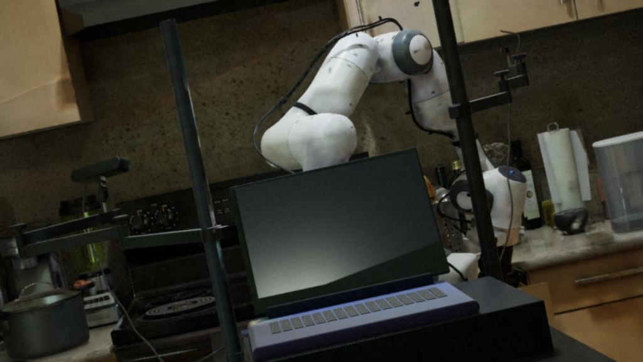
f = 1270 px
[request] which one closer to camera, the paper towels seen at (560, 150) or the open laptop computer seen at (349, 272)?
[reply] Between the paper towels seen at (560, 150) and the open laptop computer seen at (349, 272), the lens is nearest to the open laptop computer.
[request] If I'm looking through this camera, how far away is the blender jar lid seen at (70, 205) in meters?
[reply] Along the camera's viewing axis, the blender jar lid seen at (70, 205) is 3.63 m out.
[request] Give the 3D distance separating the paper towels seen at (560, 150) and the dark pot seen at (27, 331). Answer in meters.
[reply] Straight-line distance, the paper towels seen at (560, 150) to the dark pot seen at (27, 331): 1.54 m.
[request] How far into the scene is pixel (333, 285), counting from the camera in meters?
[reply] From the viewpoint of this photo, pixel (333, 285) is 2.29 m away.
[request] What's the distance to pixel (583, 97) from the camera position in meters?
[reply] From the viewpoint of this photo, pixel (583, 97) is 3.84 m away.
[request] distance camera the dark pot seen at (27, 331)
Answer in meters.
[reply] The image puts the dark pot seen at (27, 331) at a depth of 3.26 m.
